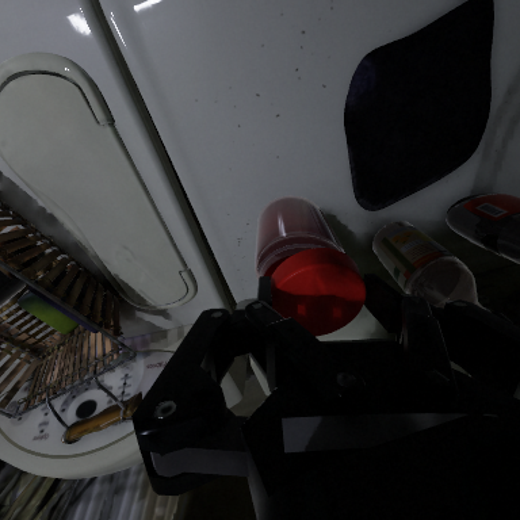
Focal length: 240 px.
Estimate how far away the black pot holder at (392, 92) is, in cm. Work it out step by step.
Physical size: about 16.8 cm
Opposite edges: (393, 40), (459, 166)
Apparent size = sqrt((459 - 393)^2 + (166 - 40)^2) = 142 px
Depth = focal length * physical size / apparent size = 240 * 16.8 / 142 = 28.4 cm
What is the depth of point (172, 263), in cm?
35.8
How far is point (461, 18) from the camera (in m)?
0.241
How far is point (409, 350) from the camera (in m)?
0.080
